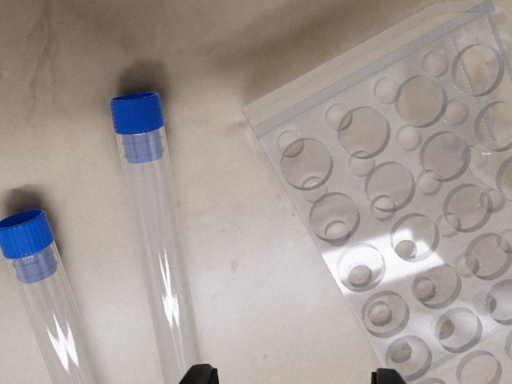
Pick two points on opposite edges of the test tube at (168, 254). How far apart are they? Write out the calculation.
Actual size ≈ 1.4 cm
Edge pixels: (140, 259), (184, 252)
Apparent size = √((184 − 140)² + (259 − 252)²) = 45 px
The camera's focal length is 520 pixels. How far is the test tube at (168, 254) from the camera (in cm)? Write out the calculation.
Depth = focal length × actual size ÷ apparent size = 520 × 1.4 ÷ 45 = 16.2 cm
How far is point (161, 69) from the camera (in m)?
0.170
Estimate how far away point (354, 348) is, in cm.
20.5
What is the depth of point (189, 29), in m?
0.169
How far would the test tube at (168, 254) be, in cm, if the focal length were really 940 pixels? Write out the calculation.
Depth = focal length × actual size ÷ apparent size = 940 × 1.4 ÷ 45 = 29.2 cm
